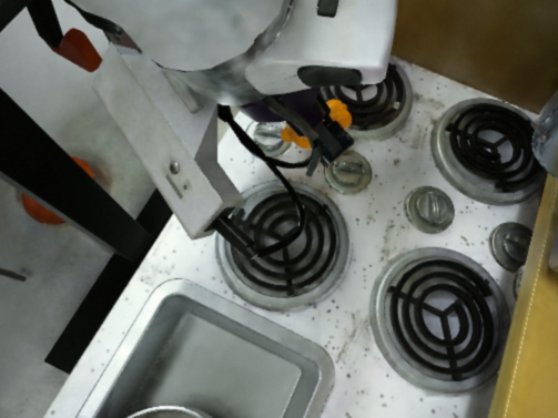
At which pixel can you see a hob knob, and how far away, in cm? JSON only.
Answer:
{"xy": [438, 207], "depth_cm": 38.3}

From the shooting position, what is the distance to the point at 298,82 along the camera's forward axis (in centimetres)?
19.9

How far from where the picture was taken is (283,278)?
36.0 cm

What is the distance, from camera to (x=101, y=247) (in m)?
0.97

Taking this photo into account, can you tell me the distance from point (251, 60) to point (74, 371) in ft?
1.03

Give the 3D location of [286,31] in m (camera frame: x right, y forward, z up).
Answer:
(0.004, 0.178, 0.082)

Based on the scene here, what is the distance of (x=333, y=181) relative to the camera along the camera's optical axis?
16.15 inches

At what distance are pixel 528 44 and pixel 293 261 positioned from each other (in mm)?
328

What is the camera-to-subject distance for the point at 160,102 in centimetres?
23.3

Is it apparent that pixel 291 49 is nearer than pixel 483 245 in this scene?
Yes

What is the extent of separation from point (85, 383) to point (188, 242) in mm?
147

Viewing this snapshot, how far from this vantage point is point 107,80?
25.5 centimetres

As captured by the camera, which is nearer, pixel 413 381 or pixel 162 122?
pixel 162 122

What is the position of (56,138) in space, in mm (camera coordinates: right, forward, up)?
(-600, 1076, 192)

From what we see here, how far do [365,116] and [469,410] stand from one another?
30.7 centimetres

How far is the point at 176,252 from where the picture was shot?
386 millimetres

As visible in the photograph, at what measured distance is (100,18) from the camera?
0.39m

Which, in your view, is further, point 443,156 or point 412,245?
point 443,156
